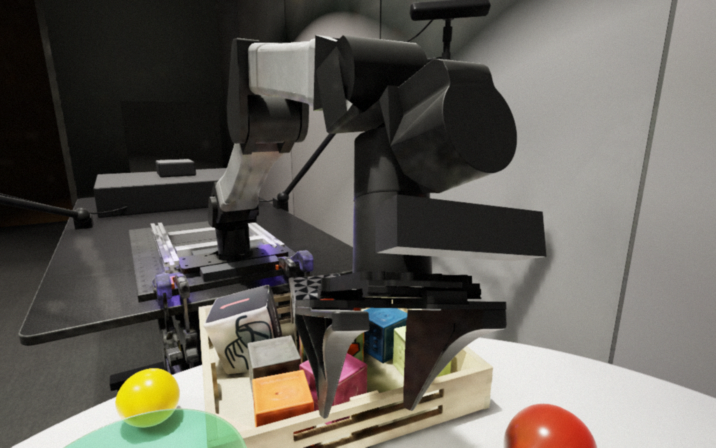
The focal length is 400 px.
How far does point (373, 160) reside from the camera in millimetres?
281

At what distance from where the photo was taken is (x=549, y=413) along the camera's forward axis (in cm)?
34.7

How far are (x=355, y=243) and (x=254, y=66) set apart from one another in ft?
0.908

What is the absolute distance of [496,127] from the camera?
0.231 metres

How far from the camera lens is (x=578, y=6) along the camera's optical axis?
3.643 feet

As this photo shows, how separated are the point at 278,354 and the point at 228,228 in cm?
35.2

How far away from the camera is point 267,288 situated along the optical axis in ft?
1.806

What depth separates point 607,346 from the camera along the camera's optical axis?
3.816 feet

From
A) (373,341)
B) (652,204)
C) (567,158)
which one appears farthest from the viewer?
(567,158)

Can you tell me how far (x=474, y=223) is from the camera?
0.204m

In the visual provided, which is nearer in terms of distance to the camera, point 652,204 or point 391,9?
point 652,204

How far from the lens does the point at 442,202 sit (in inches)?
7.85

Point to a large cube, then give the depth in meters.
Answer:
[235,323], 0.489 meters

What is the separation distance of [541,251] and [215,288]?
61.0cm

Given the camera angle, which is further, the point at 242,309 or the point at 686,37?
the point at 686,37

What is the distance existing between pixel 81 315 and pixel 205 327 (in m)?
0.266

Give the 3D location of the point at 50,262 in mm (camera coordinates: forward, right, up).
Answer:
(826, -632, -80)

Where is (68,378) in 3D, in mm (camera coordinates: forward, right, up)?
(1677, -1209, -643)
